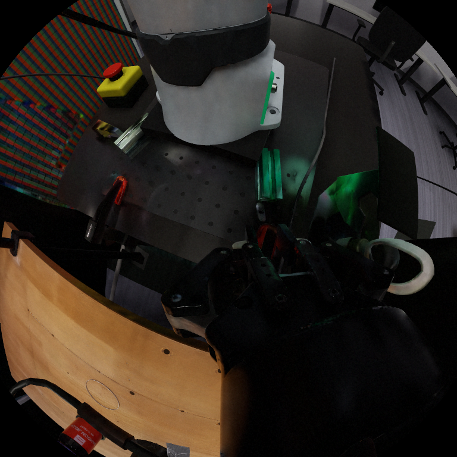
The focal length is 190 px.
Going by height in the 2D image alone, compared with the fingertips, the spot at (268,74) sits higher.
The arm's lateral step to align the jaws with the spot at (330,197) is 12 centimeters to the right.
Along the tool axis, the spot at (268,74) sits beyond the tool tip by 2 centimeters.
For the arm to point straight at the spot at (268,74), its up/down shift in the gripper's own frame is 15 centimeters up.
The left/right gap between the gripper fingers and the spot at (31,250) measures 44 centimeters to the left.
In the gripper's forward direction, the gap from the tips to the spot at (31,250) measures 5 centimeters.
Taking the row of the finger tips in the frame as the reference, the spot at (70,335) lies below it.
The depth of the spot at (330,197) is 25 centimeters.
